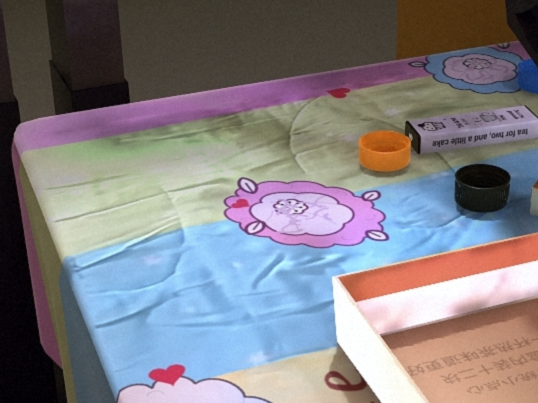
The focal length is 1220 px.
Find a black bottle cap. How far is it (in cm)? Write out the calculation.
Location: (481, 189)
Opposite edges: (455, 186), (509, 189)
Size in pixels = √((509 - 455)² + (189 - 186)²) = 54 px
Actual size ≈ 3.0 cm
Depth = focal length × actual size / size in pixels = 1220 × 3.0 / 54 = 67.8 cm
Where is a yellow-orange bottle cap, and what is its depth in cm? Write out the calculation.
Location: (388, 145)
Opposite edges: (359, 151), (409, 151)
Size in pixels = 409 - 359 = 50 px
Actual size ≈ 2.9 cm
Depth = focal length × actual size / size in pixels = 1220 × 2.9 / 50 = 70.8 cm
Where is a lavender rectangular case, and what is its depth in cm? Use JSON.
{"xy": [494, 133], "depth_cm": 73.6}
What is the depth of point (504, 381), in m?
0.527
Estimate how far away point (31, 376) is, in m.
1.126
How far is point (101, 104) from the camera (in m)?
1.040
